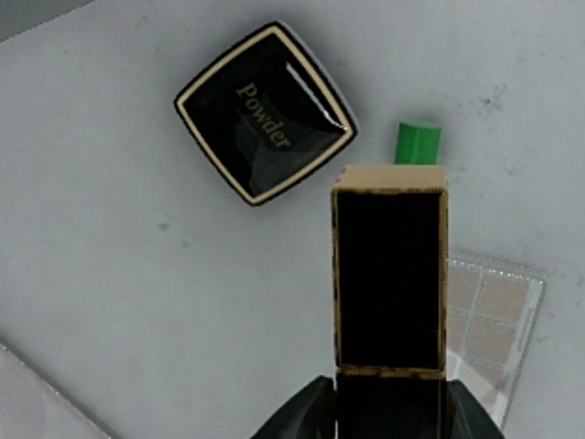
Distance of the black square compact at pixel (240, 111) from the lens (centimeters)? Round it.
30 centimeters.
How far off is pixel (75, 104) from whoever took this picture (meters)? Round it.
0.34 meters.
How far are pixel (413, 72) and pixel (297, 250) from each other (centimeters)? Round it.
11 centimeters.
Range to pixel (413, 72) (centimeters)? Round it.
31 centimeters.
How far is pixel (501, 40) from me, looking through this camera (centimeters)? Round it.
29 centimeters.
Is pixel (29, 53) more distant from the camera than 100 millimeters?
Yes.
